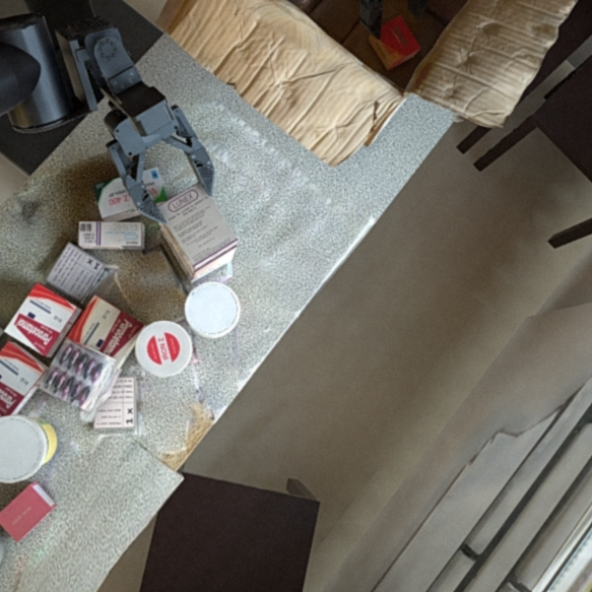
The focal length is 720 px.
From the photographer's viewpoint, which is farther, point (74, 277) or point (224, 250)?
point (74, 277)

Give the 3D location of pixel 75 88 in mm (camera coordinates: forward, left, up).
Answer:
(889, 277, 260)

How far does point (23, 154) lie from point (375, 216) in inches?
47.68

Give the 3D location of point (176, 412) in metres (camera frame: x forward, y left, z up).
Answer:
(1.111, 0.187, -0.182)

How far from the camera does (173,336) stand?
1.03 metres

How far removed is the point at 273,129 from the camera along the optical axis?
3.896 feet

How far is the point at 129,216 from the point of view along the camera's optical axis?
3.713 ft

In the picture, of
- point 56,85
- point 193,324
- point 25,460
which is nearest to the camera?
point 56,85

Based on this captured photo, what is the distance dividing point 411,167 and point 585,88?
1.00m

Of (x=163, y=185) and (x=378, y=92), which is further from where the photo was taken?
(x=163, y=185)

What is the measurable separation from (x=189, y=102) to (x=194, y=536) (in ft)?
3.41

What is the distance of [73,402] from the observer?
41.16 inches

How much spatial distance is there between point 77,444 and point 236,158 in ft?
1.70

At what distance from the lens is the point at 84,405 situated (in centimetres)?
104.6

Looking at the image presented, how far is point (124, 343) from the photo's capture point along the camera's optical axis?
107.7 centimetres

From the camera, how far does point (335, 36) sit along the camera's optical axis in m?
1.22

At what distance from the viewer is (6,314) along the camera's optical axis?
109.7cm
